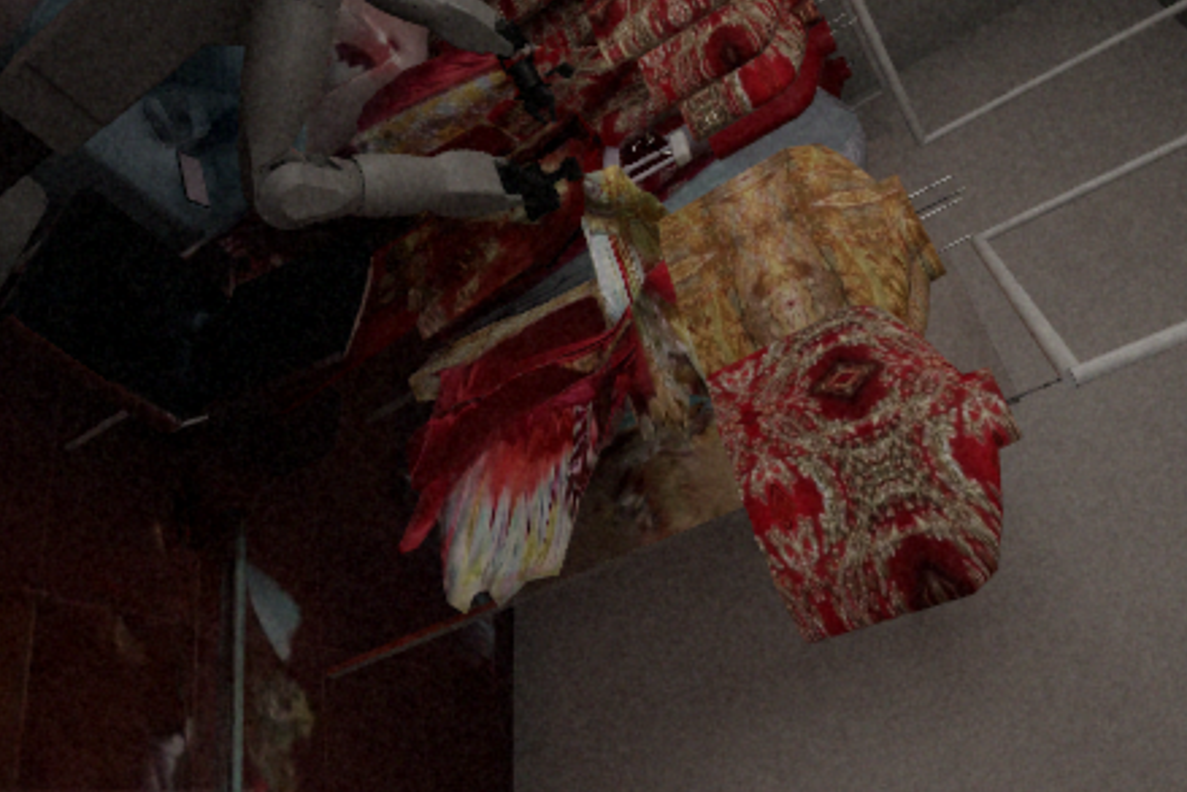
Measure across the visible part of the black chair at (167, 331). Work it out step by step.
Physical size ≈ 62.4 cm
Edges: (0, 307), (345, 357)
Size in pixels = √((345 − 0)² + (357 − 307)²) = 349 px
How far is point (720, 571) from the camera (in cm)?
306.5
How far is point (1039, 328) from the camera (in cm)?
125.6
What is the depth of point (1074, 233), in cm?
300.6
